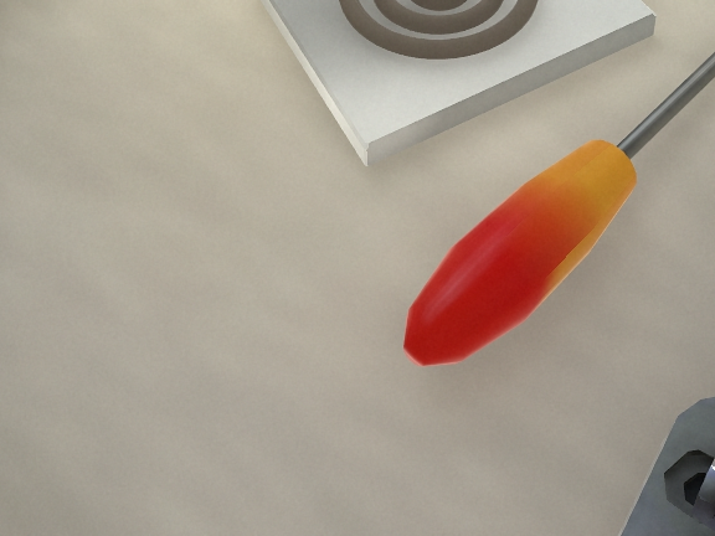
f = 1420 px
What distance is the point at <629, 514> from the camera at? 28.9 centimetres
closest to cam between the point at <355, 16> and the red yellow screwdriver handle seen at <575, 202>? the red yellow screwdriver handle seen at <575, 202>
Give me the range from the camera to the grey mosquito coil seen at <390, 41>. 38.6 centimetres
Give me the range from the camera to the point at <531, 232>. 33.0 centimetres
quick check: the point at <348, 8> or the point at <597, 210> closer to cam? the point at <597, 210>
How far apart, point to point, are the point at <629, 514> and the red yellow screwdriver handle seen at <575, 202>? 8.1 centimetres
